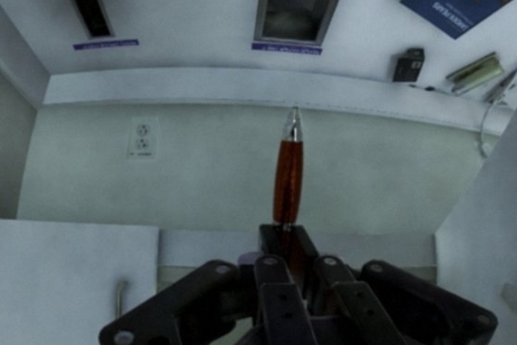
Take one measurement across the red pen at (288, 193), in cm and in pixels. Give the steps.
Actual size ≈ 1.3 cm
Opposite edges: (273, 192), (301, 195)
Size in the image = √((301 - 273)² + (195 - 192)²) = 28 px
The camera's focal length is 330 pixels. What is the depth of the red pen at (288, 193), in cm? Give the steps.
Distance = focal length · actual size / size in the image = 330 · 1.3 / 28 = 15.3 cm
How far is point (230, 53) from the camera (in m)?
0.773
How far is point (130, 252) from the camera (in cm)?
42.0
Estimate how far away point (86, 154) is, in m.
0.796
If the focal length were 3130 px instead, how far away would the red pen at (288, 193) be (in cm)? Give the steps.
Distance = focal length · actual size / size in the image = 3130 · 1.3 / 28 = 145.3 cm
